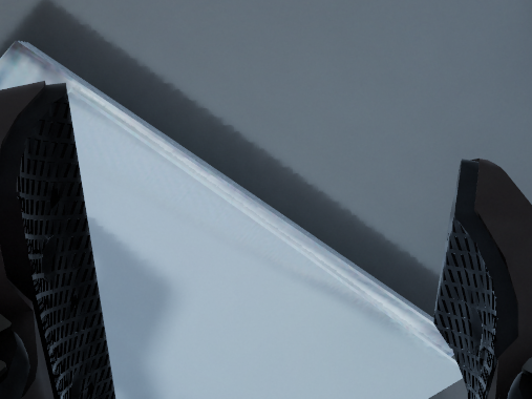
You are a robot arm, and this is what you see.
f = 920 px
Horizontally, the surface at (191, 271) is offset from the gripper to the left.
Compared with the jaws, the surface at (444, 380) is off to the right.
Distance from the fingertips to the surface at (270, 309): twelve centimetres.
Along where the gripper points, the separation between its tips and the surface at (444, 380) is six centimetres.
